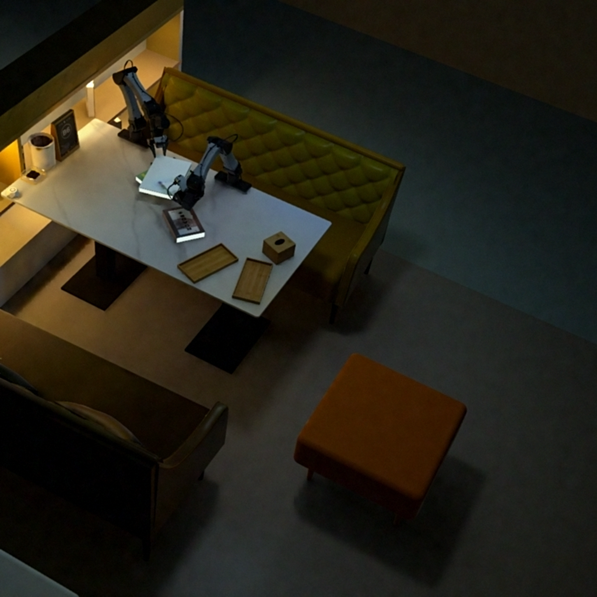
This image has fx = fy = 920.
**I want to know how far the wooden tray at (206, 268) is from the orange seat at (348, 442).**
1.08m

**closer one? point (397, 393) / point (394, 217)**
point (397, 393)

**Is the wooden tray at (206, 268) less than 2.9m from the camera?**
no

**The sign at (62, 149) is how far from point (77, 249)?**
0.81m

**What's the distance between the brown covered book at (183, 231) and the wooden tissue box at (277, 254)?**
0.49m

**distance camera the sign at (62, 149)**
4.85m

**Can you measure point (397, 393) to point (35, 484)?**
1.79m

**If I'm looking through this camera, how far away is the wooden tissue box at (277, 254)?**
4.49m

